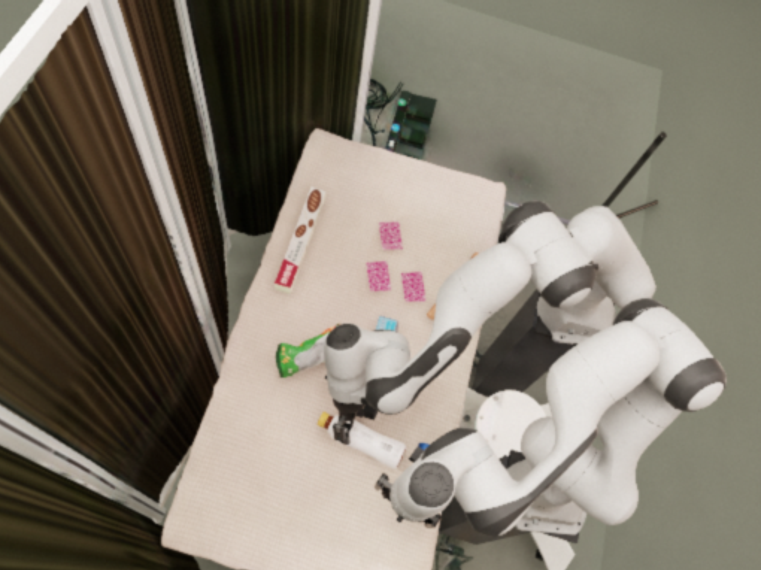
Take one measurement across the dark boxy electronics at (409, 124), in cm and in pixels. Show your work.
True size ≈ 15.7 cm
Endpoints: (393, 120), (428, 129)
Size in the image = √((428 - 393)² + (129 - 120)²) = 36 px
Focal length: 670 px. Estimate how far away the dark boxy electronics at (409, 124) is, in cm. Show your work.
Depth = focal length × true size / size in the image = 670 × 15.7 / 36 = 292.2 cm
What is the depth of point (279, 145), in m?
2.028
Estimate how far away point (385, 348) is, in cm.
137.1
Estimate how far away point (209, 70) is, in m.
1.704
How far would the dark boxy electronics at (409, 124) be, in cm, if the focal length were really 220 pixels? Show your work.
Depth = focal length × true size / size in the image = 220 × 15.7 / 36 = 95.9 cm
